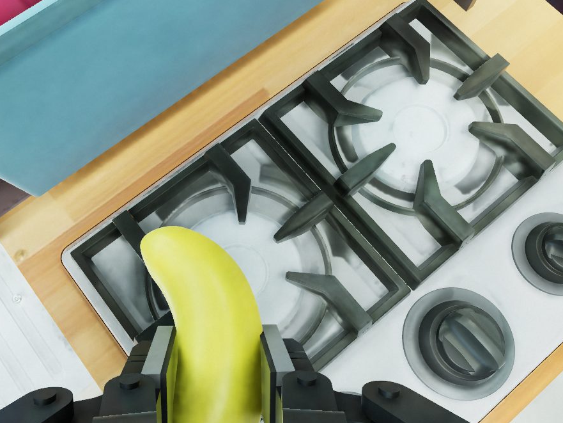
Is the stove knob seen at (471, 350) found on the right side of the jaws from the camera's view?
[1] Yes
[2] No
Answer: 1
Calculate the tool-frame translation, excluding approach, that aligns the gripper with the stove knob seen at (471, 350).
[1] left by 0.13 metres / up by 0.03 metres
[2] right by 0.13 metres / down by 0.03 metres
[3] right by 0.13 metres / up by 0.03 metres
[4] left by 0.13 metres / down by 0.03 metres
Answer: 2
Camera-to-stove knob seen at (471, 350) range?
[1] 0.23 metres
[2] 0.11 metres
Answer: 1
